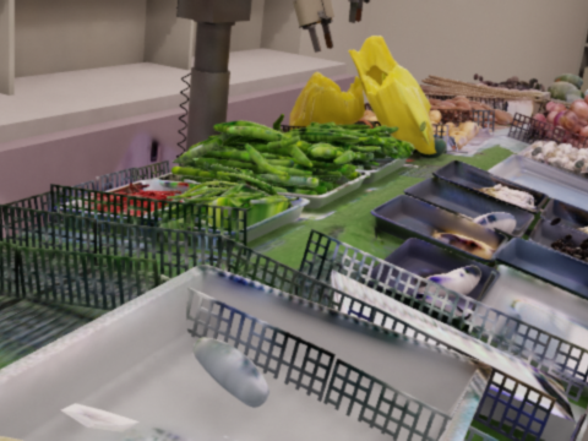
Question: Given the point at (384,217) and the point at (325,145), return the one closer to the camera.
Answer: the point at (384,217)

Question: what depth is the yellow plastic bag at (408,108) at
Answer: 2.94 meters

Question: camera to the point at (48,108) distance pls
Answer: 3.56 meters

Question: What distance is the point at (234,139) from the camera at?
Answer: 2.61 meters

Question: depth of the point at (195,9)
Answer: 3.14 meters

